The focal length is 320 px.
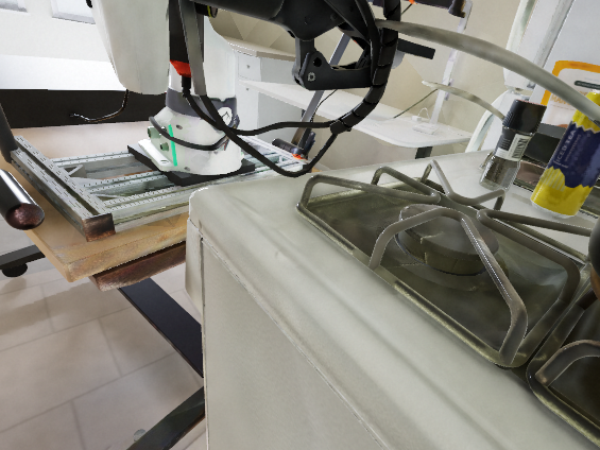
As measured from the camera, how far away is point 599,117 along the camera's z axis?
5.66 inches

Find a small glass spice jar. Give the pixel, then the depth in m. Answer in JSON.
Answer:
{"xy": [513, 148], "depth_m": 0.392}

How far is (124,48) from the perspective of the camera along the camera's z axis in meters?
0.14

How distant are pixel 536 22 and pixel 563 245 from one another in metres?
0.64

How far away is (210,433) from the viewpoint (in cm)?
43.8

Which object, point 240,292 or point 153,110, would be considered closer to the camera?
point 240,292

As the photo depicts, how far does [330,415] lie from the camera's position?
17.9cm

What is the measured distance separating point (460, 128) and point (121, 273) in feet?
6.55

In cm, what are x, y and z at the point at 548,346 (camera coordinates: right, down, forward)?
(15.3, 7.5, 17.7)

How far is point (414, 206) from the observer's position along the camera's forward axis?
31.8cm

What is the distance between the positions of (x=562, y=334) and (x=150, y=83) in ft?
0.91

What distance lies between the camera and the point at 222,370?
331 mm

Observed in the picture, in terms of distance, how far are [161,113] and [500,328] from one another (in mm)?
670

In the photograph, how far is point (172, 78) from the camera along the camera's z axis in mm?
599

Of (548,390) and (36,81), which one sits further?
(36,81)

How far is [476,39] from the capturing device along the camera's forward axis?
157 mm

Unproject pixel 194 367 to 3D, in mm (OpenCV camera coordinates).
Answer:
(-317, 447, 1042)

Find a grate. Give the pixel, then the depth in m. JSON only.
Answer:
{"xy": [511, 346], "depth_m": 0.161}

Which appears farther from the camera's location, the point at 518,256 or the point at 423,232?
the point at 518,256
